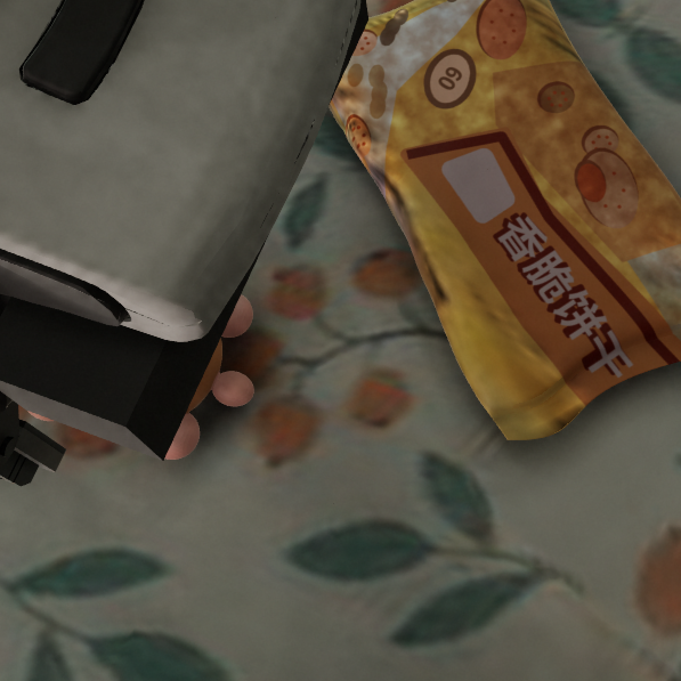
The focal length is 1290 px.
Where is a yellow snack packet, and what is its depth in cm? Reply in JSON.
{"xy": [549, 173], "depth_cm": 42.8}
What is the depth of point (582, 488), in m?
0.41
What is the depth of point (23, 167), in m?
0.17
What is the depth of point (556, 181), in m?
0.43
